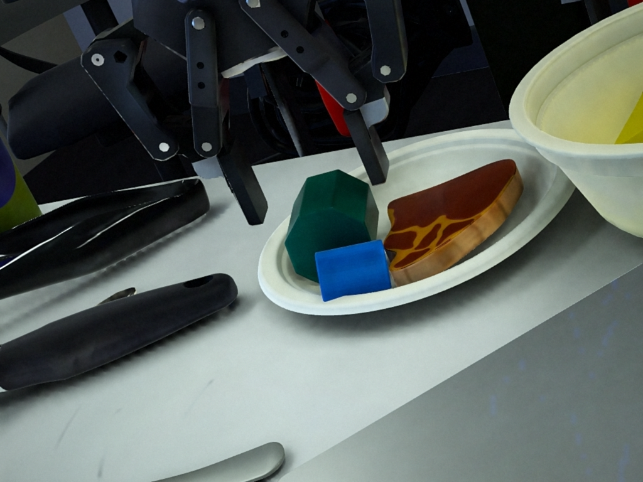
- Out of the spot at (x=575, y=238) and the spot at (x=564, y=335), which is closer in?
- The spot at (x=564, y=335)
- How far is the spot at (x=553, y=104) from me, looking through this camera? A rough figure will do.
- Approximately 49 centimetres
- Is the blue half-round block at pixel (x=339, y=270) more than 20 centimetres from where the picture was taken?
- Yes
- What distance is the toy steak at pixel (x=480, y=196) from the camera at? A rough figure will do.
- Approximately 51 centimetres
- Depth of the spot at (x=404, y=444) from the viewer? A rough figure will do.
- Approximately 31 centimetres
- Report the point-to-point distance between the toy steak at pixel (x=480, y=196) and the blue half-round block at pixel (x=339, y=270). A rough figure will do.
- Approximately 8 centimetres
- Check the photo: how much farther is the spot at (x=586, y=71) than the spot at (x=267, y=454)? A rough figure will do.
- Approximately 8 centimetres
